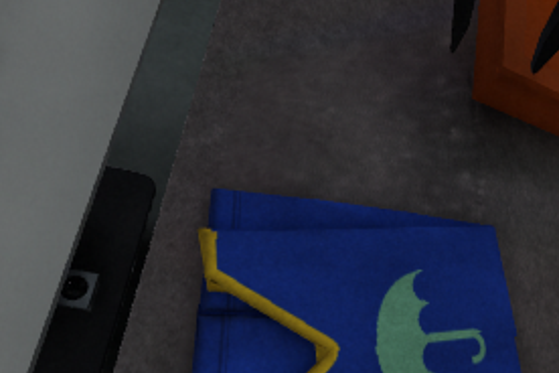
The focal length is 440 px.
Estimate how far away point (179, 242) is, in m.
0.287
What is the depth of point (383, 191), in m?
0.357
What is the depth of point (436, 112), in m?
0.405
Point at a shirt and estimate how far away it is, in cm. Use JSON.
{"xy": [377, 351], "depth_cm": 29.4}
